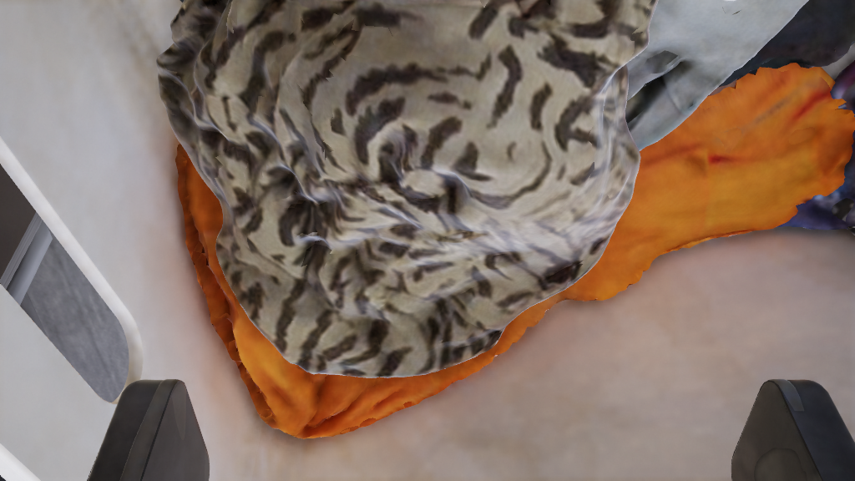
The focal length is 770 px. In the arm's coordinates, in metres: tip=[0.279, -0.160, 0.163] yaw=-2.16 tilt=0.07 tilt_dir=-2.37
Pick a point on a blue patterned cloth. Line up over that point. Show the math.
Blue patterned cloth: at (817, 207)
Spot straight below the gripper: (430, 109)
Error right in the image ≈ 0.172 m
Error up in the image ≈ -0.114 m
Image right, in the arm's axes = (cos(yaw), sin(yaw)) = (cos(-2.16), sin(-2.16)) = (-0.556, -0.831)
Image up, in the arm's axes = (-sin(yaw), cos(yaw)) = (0.831, -0.556)
Move = error right × image right + error up × image up = 0.172 × (-0.556, -0.831) + (-0.114) × (0.831, -0.556) = (-0.190, -0.080) m
Goal = tip + move = (0.279, -0.160) + (-0.190, -0.080) = (0.089, -0.240) m
Distance to move = √((-0.190)² + (-0.080)²) = 0.206 m
Lined up before the move (within 0.02 m)? 0.206 ≥ 0.02, so no
